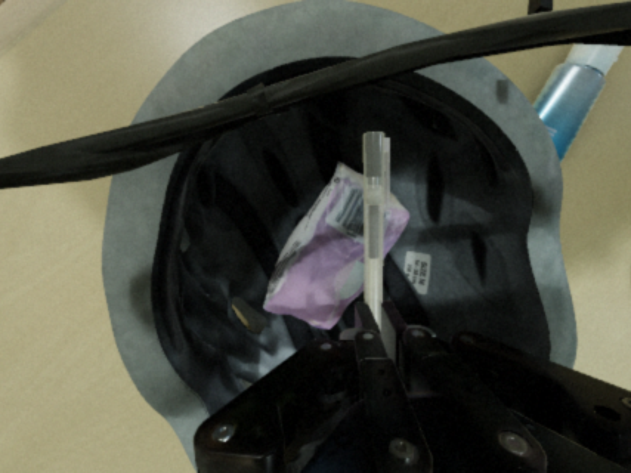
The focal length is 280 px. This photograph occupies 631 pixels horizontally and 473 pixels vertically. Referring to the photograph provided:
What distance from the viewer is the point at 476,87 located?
0.345 feet

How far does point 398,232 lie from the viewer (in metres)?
0.189

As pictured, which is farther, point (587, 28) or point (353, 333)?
point (353, 333)

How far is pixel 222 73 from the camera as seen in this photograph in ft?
0.338

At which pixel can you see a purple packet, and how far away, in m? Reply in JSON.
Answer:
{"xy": [322, 243], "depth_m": 0.182}

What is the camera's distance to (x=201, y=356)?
156mm

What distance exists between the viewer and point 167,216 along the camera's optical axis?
120 mm

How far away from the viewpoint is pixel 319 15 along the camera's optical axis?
102mm

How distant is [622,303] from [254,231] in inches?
14.08

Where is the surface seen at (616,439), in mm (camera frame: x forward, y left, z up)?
(67, -76, -51)

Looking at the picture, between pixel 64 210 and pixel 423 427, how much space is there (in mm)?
285

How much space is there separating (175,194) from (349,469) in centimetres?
10.9

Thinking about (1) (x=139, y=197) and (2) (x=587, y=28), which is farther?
(1) (x=139, y=197)

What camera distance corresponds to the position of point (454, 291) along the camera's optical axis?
20.6 cm

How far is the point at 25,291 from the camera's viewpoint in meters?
0.248

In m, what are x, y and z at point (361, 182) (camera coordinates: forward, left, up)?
(0.184, -0.031, 0.035)

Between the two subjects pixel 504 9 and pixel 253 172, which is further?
pixel 504 9

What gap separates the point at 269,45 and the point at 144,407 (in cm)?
31.2
